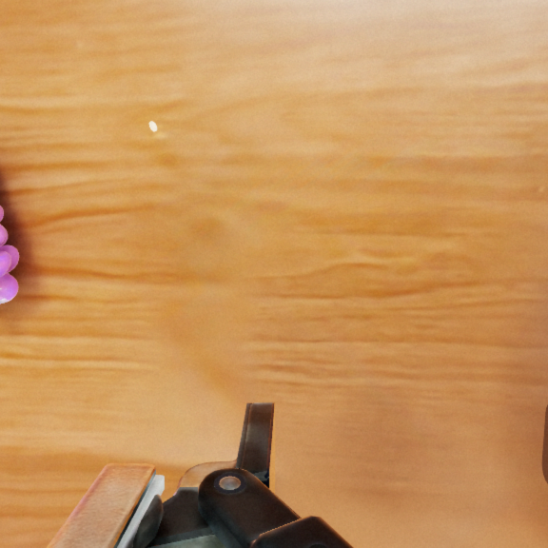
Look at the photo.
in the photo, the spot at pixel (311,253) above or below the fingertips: above
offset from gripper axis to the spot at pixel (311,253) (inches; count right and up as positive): (-0.9, 1.1)
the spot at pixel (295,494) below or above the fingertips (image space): below
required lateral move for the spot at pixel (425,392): right
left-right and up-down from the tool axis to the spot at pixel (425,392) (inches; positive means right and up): (1.2, -1.3)
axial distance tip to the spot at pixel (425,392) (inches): 4.0
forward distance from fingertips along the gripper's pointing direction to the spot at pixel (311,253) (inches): 4.3
